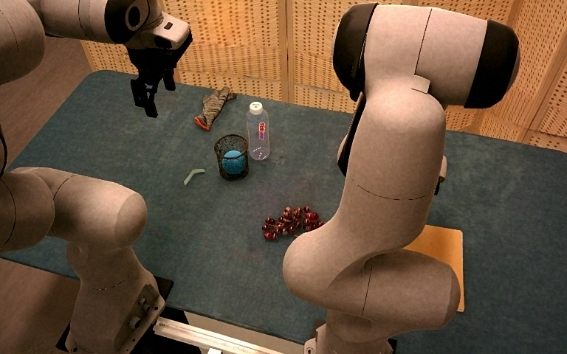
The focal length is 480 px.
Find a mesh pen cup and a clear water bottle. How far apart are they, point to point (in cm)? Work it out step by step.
Mesh pen cup: at (244, 175), depth ≈ 127.5 cm
Clear water bottle: at (255, 122), depth ≈ 121.0 cm
Offset in the image plane ≈ 13.6 cm
Depth offset = 127.5 - 121.0 = 6.5 cm
Total distance = √(offset in the image plane² + depth offset²) = √(13.6² + 6.5²) = 15.1 cm
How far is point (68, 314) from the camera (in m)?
1.834
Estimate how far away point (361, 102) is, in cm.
80.0
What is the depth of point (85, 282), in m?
0.906
